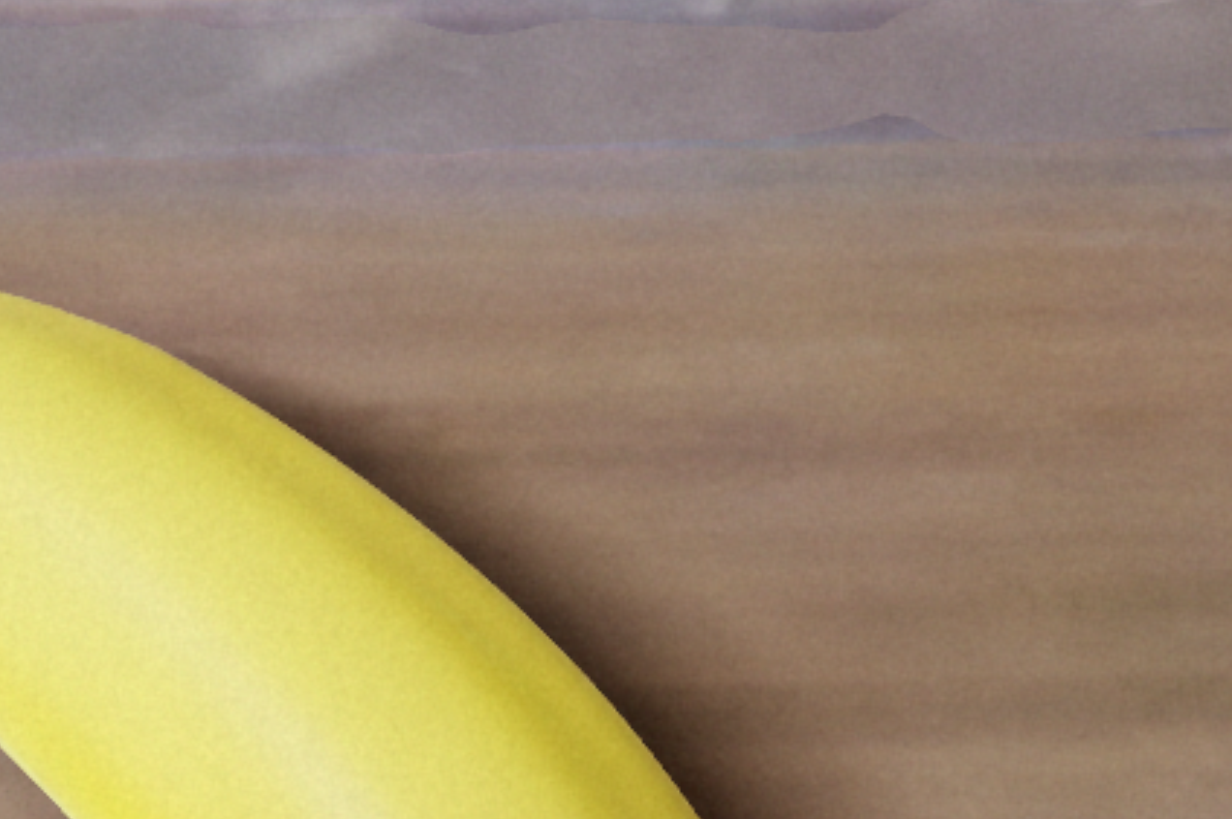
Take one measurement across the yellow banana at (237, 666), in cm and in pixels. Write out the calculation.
Real size ≈ 3.4 cm
Edges: (69, 816), (410, 514)
Size in pixels = √((410 - 69)² + (816 - 514)²) = 456 px
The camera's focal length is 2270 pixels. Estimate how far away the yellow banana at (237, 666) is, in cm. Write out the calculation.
Distance from the camera = focal length × real size / size in pixels = 2270 × 3.4 / 456 = 16.9 cm
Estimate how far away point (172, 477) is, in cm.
17.1
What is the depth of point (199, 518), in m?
0.168
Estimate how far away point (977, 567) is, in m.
0.206
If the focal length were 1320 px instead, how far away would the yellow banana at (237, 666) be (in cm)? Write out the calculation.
Distance from the camera = focal length × real size / size in pixels = 1320 × 3.4 / 456 = 9.8 cm
